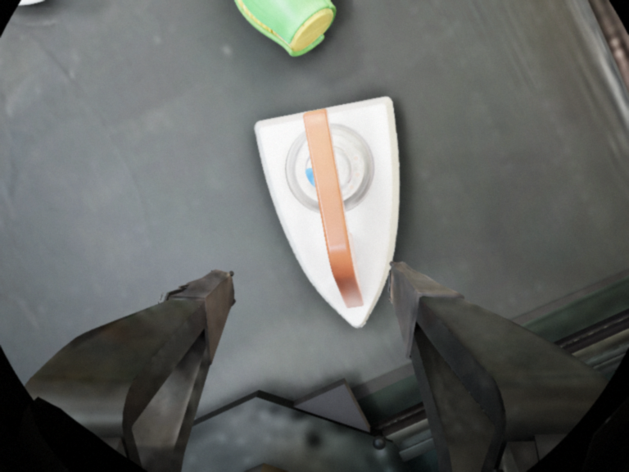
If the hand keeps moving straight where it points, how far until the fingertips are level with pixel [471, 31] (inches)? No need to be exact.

6 in

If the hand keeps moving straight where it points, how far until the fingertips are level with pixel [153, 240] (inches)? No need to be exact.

4 in

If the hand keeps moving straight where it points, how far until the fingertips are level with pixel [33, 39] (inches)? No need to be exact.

7 in

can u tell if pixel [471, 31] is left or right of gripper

right

